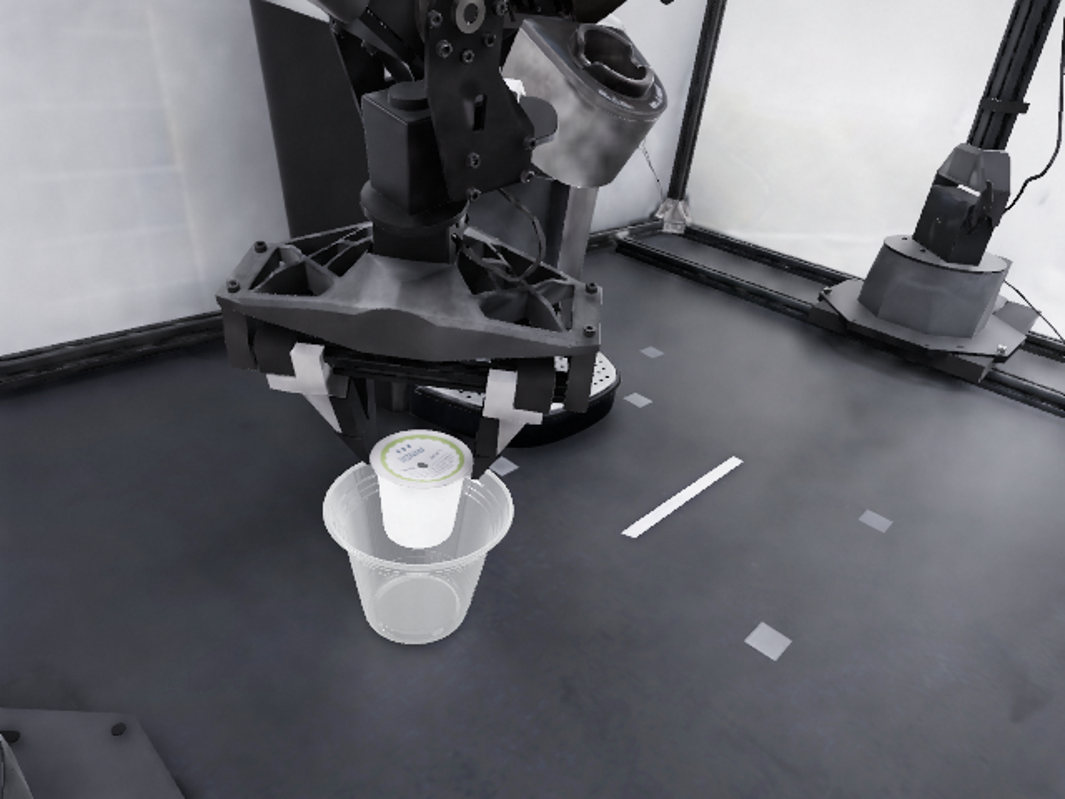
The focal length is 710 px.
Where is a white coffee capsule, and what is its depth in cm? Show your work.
Position in the image: (435, 458)
Opposite edges: (421, 429), (421, 547)
Size in the image = 547 - 429 = 118 px
Real size ~ 6.0 cm
Distance from the camera = focal length * real size / size in the image = 710 * 6.0 / 118 = 36.1 cm
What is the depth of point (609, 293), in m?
0.869
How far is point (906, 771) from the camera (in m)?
0.340
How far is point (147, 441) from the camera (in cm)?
50.4
